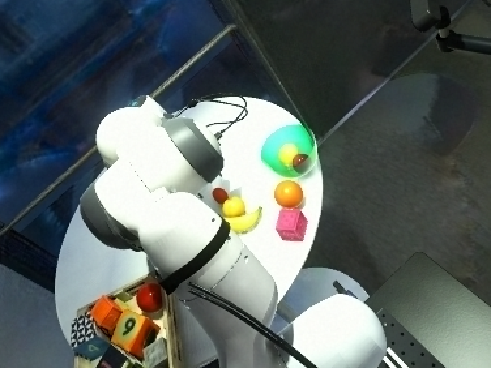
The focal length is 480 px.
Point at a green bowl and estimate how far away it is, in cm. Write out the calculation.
Pixel: (297, 136)
Edge pixels: (261, 159), (315, 145)
Apparent span = √((315 − 261)² + (159 − 145)²) = 56 px
Actual span ≈ 15.0 cm
Distance from the camera = focal length × actual span / apparent span = 480 × 15.0 / 56 = 128.6 cm
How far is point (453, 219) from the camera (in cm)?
206.4
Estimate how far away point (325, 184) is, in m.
2.524
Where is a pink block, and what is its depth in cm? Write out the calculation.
Pixel: (287, 218)
Edge pixels: (287, 241), (295, 209)
Apparent span = √((295 − 287)² + (241 − 209)²) = 33 px
Actual span ≈ 8.3 cm
Distance from the camera = focal length × actual span / apparent span = 480 × 8.3 / 33 = 120.7 cm
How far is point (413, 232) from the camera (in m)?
2.119
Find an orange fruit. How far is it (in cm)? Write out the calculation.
Pixel: (282, 197)
Edge pixels: (274, 194), (302, 194)
Apparent span = 302 − 274 = 28 px
Actual span ≈ 6.9 cm
Distance from the camera = focal length × actual span / apparent span = 480 × 6.9 / 28 = 118.3 cm
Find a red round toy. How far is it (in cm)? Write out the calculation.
Pixel: (146, 295)
Edge pixels: (149, 283), (149, 312)
Apparent span = 312 − 283 = 29 px
Actual span ≈ 6.9 cm
Distance from the camera = focal length × actual span / apparent span = 480 × 6.9 / 29 = 114.2 cm
